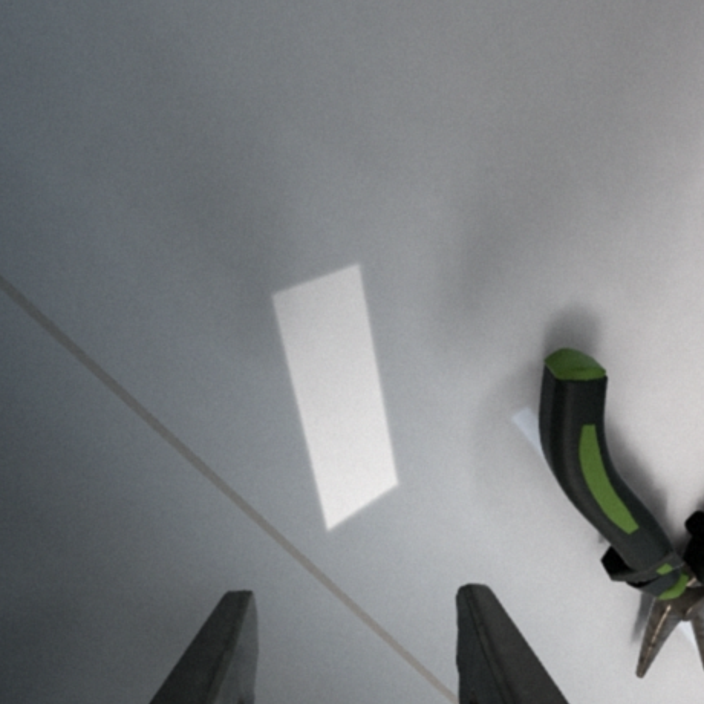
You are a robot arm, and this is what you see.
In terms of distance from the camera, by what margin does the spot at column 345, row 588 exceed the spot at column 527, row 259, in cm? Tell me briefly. About 3.9 cm further away.
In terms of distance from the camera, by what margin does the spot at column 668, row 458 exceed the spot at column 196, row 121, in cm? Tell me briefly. About 3.2 cm further away.
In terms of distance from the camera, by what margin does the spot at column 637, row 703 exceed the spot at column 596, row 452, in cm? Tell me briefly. About 5.7 cm further away.
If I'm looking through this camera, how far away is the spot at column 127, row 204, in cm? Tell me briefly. Close to 12.0 cm.
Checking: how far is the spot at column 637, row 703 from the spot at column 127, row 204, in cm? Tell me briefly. ~21.9 cm
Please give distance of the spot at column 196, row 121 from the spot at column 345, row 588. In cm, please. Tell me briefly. 13.4 cm
